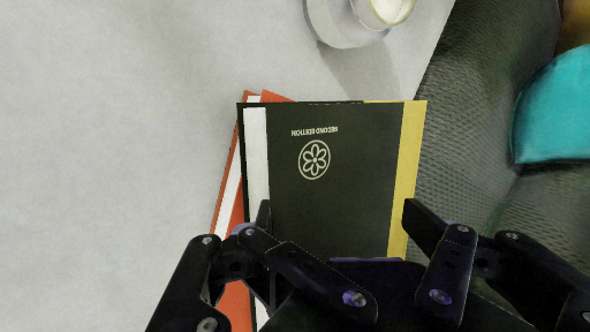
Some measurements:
How much left-right adjustment before the fingers are lined up with pixel column 134, row 156?
left by 0.150 m
how far ahead of the gripper tips is pixel column 160, row 228 along its axis
about 0.023 m
Should the hand be moved left or right to match up with pixel column 160, row 228?
left
Where's pixel column 115, row 209 relative to you, gripper frame, all three ways?
left by 0.166 m, then down by 0.009 m, then forward by 0.010 m
Looking down the gripper's axis, how far ahead of the tips is pixel column 134, row 156?
about 0.019 m
